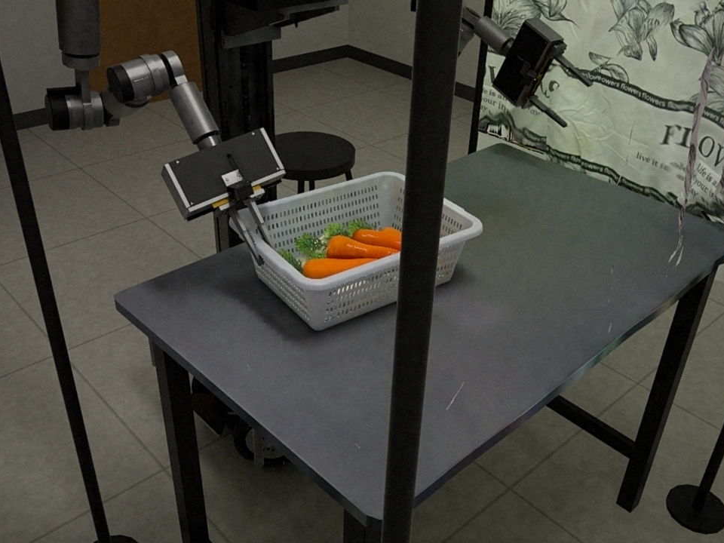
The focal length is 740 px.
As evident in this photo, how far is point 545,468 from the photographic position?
1.862 meters

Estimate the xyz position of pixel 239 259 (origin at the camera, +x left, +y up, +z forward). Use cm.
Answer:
(20.8, 2.0, 125.8)

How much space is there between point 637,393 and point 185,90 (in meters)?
1.597

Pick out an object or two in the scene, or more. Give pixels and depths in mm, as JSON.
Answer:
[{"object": "orange carrot", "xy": [335, 251], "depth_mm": 1146}, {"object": "white plastic basket", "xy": [312, 298], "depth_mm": 1046}]

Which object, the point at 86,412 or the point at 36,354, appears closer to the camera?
the point at 86,412

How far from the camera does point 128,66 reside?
41.31 inches

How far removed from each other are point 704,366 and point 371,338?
5.075 ft

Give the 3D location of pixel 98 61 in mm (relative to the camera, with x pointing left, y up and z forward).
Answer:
(442, 352, 1249)

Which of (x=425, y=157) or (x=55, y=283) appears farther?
(x=55, y=283)

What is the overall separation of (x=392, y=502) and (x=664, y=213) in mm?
1073

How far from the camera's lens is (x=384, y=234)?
119.2 cm

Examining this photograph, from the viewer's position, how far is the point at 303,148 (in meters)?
2.393

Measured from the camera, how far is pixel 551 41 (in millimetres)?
1437

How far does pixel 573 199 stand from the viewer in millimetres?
1493

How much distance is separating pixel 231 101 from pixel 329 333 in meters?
0.754

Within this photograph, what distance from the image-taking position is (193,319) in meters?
1.110

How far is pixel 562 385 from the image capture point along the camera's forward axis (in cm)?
101.3

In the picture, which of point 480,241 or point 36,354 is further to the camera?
point 36,354
